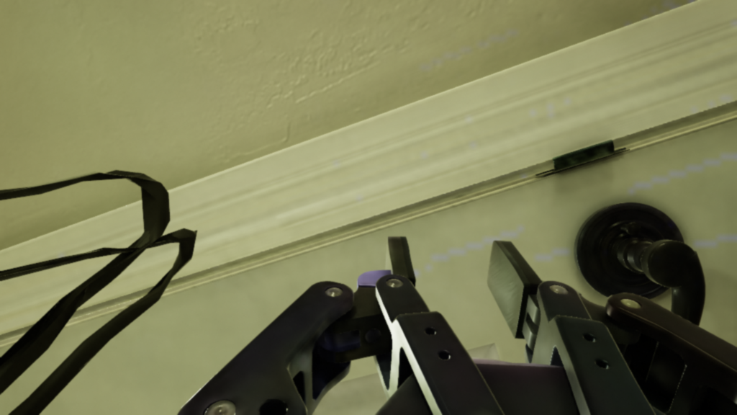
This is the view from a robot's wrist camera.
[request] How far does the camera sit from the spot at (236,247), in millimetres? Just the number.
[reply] 299
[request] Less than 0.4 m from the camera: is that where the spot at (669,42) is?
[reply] Yes.
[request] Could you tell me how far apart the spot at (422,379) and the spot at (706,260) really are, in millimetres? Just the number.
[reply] 273
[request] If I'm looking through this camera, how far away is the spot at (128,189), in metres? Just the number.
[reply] 0.317
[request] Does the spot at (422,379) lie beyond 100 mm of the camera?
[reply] No.
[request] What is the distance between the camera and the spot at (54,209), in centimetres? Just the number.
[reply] 32.8
